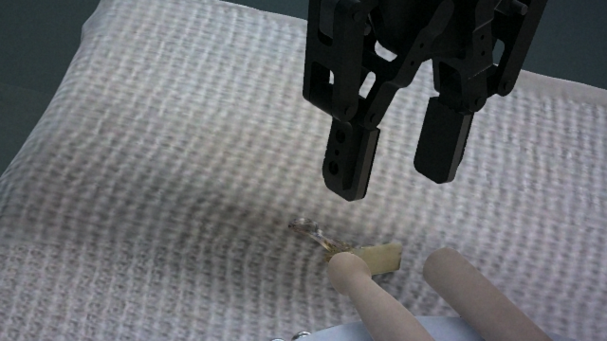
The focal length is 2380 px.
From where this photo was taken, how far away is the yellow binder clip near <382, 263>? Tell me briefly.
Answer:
Looks like 1138 millimetres.
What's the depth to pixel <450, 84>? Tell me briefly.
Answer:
Estimated at 1124 millimetres.
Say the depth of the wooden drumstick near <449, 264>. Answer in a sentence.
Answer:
It's roughly 816 millimetres from the lens.
